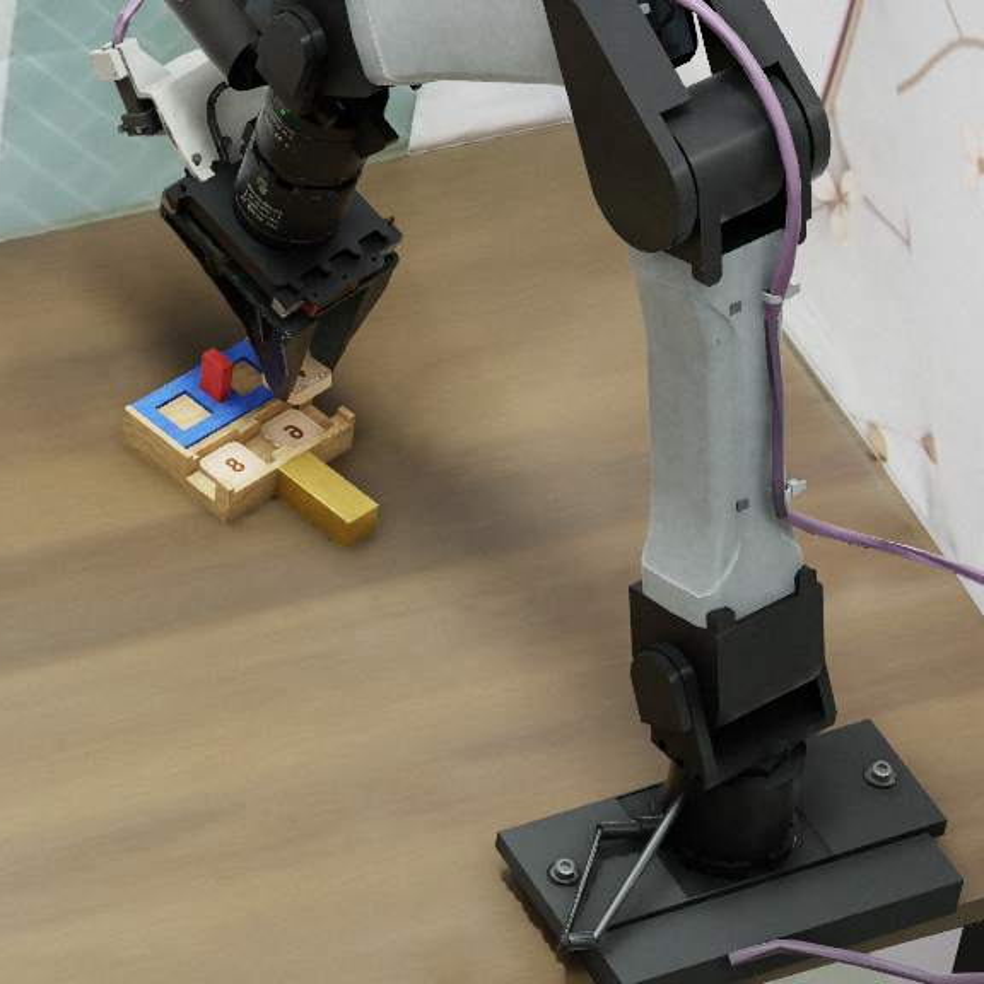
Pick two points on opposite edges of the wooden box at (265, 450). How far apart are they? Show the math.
Actual size ~ 13.5 cm
Opposite edges: (169, 383), (375, 528)
Size in pixels = sqrt((375 - 169)**2 + (528 - 383)**2) = 252 px
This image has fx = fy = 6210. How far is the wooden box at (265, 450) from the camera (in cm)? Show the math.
Distance = focal length * actual size / size in pixels = 6210 * 13.5 / 252 = 332.7 cm
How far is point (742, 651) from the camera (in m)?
2.877
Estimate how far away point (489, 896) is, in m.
2.966
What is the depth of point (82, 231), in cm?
329.6
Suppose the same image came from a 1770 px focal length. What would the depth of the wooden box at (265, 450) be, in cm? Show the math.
Distance = focal length * actual size / size in pixels = 1770 * 13.5 / 252 = 94.8 cm
